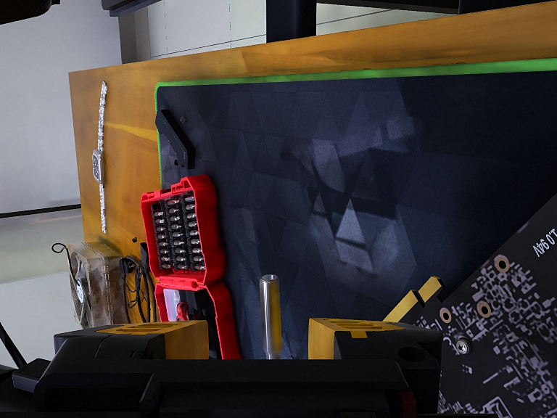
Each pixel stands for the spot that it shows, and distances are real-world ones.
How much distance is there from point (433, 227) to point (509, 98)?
0.071m

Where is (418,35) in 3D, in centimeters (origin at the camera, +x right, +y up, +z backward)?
(6.6, 8.2, -26.2)

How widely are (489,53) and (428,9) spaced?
60.8 centimetres

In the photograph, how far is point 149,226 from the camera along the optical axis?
57.2 centimetres

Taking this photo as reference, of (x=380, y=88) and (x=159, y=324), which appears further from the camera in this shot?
(x=380, y=88)

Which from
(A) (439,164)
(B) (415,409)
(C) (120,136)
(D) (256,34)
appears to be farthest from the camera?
(D) (256,34)

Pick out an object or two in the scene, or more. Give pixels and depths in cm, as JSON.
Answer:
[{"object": "red screwdriver bit case", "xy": [194, 236], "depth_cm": 49.4}, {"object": "charger cable", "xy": [148, 306], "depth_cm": 64.8}, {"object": "black angular bar", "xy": [175, 133], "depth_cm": 50.1}, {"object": "silver rod", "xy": [272, 324], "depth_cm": 18.9}, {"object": "silver wristwatch", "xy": [98, 173], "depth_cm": 76.2}, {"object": "black cables", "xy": [128, 266], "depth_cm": 69.8}]

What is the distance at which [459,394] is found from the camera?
0.216 m

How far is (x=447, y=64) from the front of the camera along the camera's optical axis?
24.9 cm

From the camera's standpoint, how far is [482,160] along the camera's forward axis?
0.236 meters

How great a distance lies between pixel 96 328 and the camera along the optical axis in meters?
0.149

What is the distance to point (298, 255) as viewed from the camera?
0.369 meters

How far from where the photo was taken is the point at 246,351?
456mm

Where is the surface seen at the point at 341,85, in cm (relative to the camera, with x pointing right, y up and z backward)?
(3.5, 6.9, -30.9)

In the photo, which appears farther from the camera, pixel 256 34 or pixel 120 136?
pixel 256 34

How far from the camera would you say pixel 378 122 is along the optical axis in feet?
0.943

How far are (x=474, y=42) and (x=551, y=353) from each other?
0.428 feet

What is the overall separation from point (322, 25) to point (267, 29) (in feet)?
3.479
